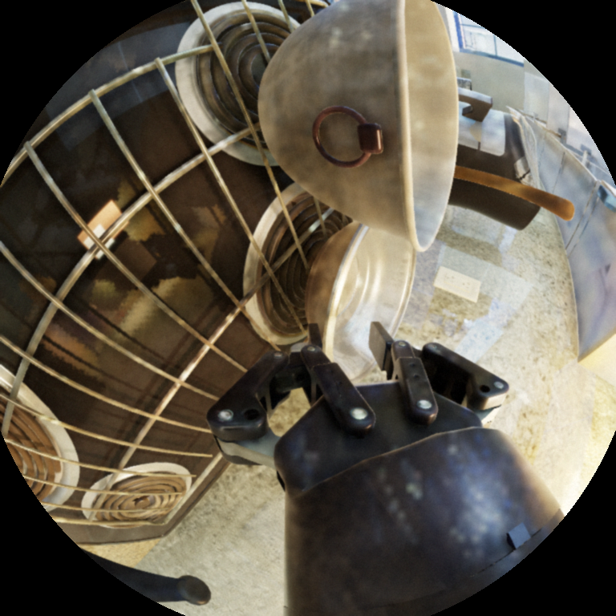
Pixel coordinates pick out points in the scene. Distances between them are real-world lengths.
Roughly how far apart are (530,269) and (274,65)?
2.321 feet

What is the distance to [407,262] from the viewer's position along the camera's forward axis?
0.329 m

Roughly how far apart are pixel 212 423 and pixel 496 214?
650mm

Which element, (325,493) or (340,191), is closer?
(325,493)

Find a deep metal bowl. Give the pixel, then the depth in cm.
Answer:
(352, 96), 5.7 cm

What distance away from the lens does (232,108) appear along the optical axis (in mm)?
118

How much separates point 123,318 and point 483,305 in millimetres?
587

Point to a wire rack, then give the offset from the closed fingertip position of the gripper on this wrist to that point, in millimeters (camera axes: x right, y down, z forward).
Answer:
(49,312), offset (-175, -17, -102)

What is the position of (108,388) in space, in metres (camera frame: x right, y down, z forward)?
(-0.163, 0.066, 0.128)

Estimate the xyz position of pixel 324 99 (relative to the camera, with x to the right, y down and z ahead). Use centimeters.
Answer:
(0.7, -8.2, 6.4)

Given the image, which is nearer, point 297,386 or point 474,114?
point 297,386

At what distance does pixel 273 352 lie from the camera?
0.119 metres

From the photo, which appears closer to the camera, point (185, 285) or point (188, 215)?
point (188, 215)

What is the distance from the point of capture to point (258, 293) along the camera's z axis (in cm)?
27.9

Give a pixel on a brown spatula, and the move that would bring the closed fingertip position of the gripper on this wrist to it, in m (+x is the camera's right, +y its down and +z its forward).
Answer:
(496,182), offset (0.202, -0.171, 0.008)

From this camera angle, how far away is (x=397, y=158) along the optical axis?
0.218 feet

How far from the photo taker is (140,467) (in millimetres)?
166

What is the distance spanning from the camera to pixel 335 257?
0.687 ft

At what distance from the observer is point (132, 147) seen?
0.286 ft

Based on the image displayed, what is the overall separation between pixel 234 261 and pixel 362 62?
0.592 ft
